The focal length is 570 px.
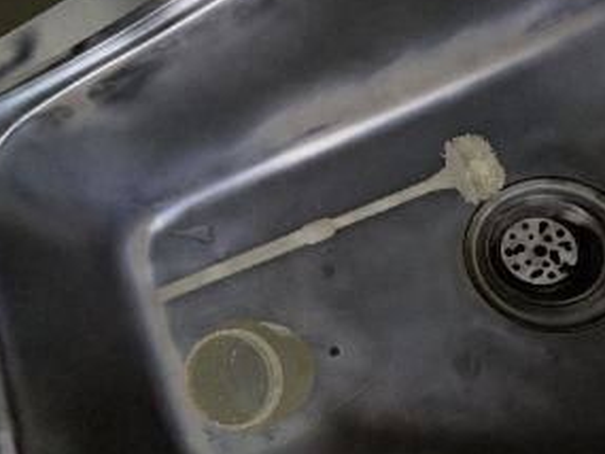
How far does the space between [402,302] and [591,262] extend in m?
0.137

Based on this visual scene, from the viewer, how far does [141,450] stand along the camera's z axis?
15.30 inches

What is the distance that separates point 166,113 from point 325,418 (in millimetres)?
259

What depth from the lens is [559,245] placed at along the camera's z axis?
1.562 ft

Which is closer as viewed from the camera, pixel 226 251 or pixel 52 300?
pixel 52 300

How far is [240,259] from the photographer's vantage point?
18.35 inches

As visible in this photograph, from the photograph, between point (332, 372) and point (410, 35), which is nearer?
point (410, 35)

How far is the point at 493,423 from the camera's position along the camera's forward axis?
432mm

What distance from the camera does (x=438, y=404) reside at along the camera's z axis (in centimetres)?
43.9

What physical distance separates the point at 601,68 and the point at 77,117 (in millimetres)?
373

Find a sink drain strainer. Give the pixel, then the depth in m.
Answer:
[565, 293], 0.467 m

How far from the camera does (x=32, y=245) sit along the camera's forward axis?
14.16 inches

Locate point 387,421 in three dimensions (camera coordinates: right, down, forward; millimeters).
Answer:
(55, 142, 442)

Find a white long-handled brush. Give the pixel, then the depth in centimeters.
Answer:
(468, 162), 41.9 centimeters

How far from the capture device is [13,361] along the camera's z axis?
29.5cm

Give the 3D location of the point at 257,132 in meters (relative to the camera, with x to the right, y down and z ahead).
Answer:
(-0.042, -0.077, 0.464)

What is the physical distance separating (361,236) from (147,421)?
219mm

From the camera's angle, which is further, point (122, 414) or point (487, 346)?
point (487, 346)

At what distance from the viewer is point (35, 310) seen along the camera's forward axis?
13.21 inches
